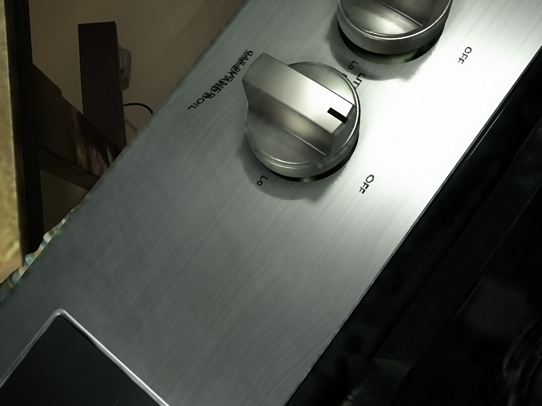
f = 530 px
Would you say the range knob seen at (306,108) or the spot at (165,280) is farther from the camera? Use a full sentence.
Of the range knob seen at (306,108) and the spot at (165,280), the more remote from the camera is the spot at (165,280).
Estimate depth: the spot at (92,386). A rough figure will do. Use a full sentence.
Looking through the camera, the spot at (92,386) is about 23 centimeters away.
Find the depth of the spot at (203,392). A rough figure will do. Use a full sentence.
The spot at (203,392) lies at roughly 22 centimeters from the camera.
